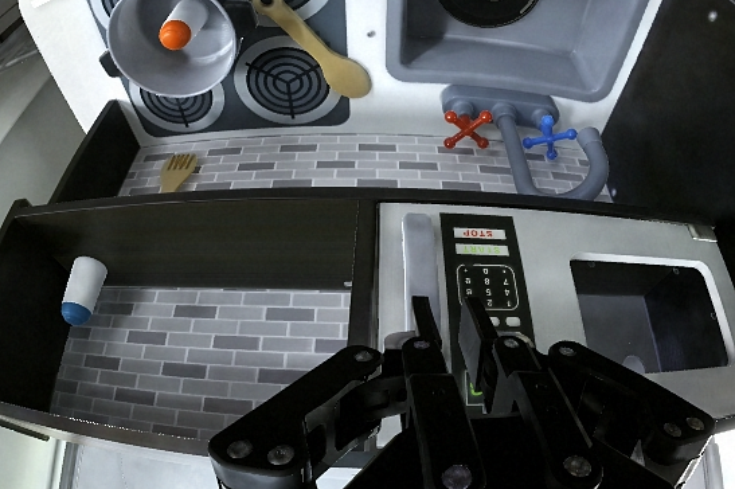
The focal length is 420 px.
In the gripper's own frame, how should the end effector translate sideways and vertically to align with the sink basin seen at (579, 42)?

right by 214 millimeters; up by 202 millimeters

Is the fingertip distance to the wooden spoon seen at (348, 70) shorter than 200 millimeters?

no

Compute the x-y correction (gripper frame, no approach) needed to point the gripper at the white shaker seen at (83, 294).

left by 279 millimeters; down by 44 millimeters

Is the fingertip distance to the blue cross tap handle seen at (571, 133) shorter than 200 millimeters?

no

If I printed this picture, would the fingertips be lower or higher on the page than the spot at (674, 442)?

higher

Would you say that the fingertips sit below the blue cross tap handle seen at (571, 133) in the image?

yes

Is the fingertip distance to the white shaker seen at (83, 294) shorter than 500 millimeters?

yes

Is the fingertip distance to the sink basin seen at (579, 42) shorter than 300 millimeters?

no

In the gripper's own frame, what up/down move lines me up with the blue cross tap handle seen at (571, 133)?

up by 84 millimeters

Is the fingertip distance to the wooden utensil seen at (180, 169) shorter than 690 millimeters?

yes

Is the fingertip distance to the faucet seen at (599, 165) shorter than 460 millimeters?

yes

